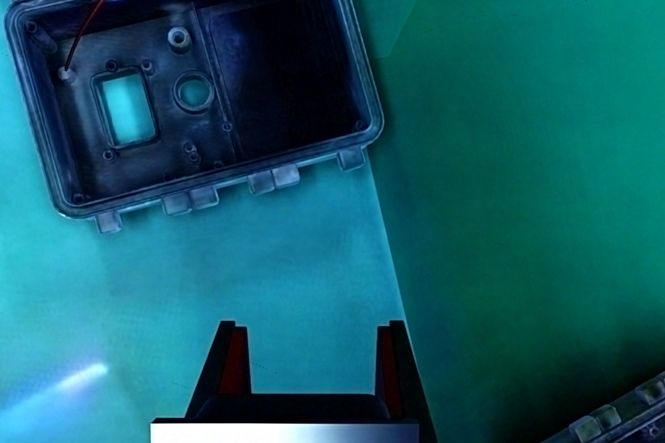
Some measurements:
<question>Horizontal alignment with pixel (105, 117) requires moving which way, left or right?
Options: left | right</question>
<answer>left</answer>
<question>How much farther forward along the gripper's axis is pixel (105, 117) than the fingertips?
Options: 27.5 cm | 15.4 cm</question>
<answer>15.4 cm</answer>
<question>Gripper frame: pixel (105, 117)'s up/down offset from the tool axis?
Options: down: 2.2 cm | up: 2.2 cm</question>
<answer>up: 2.2 cm</answer>
